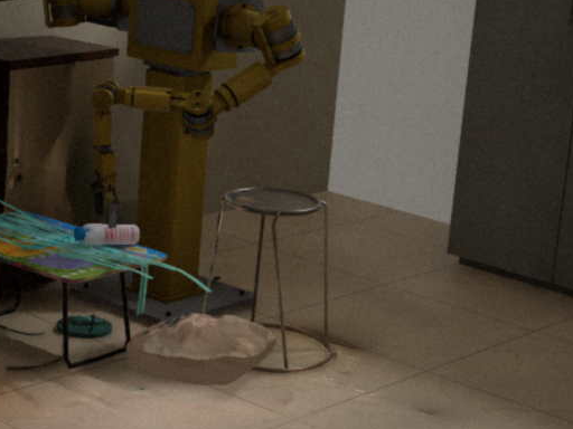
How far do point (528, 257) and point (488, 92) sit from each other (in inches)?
23.77

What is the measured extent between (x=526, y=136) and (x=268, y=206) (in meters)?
1.32

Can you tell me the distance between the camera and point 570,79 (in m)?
5.22

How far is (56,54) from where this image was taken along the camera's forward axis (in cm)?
486.4

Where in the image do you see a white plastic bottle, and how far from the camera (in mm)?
(101, 236), 4399 mm

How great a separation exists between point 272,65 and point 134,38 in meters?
0.57

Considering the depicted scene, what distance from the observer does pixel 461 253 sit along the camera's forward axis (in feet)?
18.39

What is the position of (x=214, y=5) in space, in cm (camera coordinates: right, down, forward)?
(-21.7, -63.1, 460.9)

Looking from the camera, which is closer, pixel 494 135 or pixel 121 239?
pixel 121 239

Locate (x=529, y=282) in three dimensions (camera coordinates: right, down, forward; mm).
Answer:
(873, 243, 5505)

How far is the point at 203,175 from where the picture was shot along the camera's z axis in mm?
4864

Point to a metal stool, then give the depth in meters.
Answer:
[270, 198], 4.515 meters

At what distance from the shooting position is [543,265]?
5.39 meters

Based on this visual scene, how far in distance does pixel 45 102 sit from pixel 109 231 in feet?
2.09

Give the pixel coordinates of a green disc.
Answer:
[93, 327]

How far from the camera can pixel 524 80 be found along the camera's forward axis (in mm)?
5336

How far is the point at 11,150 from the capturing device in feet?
15.59

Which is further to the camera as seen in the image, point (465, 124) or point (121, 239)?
point (465, 124)

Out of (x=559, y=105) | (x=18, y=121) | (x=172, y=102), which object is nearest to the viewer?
(x=172, y=102)

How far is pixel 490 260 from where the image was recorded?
217.68 inches
